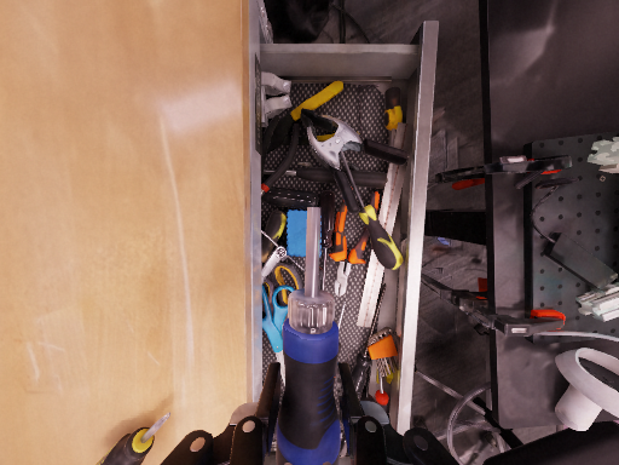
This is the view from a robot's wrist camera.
* **camera-to-hand controller at column 582, row 373 distance:** 27.4cm
* **the surface at column 573, row 397 camera range:** 30.9cm
* **which nearer the blue screwdriver at column 311, row 345 vs the surface at column 492, row 250:** the blue screwdriver at column 311, row 345
